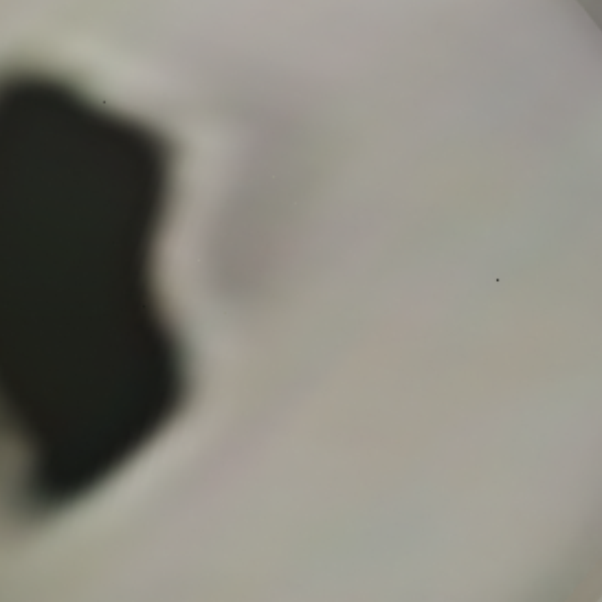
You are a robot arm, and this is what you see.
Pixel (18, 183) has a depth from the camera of 83 mm.
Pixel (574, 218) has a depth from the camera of 84 mm.
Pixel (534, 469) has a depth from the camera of 82 mm.
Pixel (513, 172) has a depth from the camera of 84 mm.
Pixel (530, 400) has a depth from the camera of 82 mm.
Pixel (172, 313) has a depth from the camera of 82 mm.
